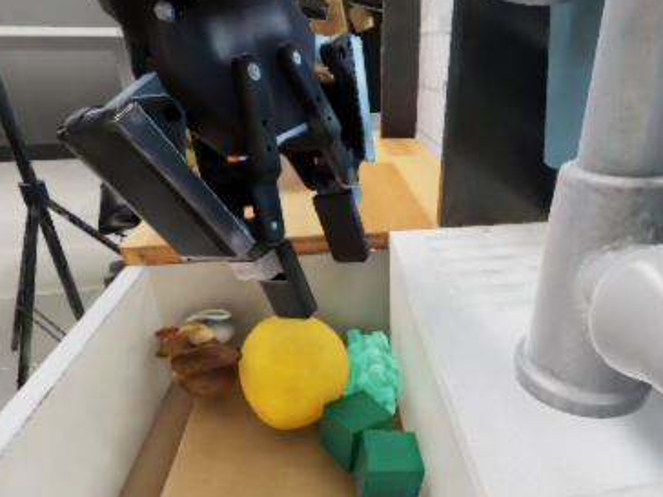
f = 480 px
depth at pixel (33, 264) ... 97.4 centimetres
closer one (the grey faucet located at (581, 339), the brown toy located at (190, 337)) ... The grey faucet
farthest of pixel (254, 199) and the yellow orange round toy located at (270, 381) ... The yellow orange round toy located at (270, 381)
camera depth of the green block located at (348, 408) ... 26.6 centimetres
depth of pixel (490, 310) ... 21.2 centimetres
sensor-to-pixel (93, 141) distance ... 16.1 centimetres
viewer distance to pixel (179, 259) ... 32.0 centimetres
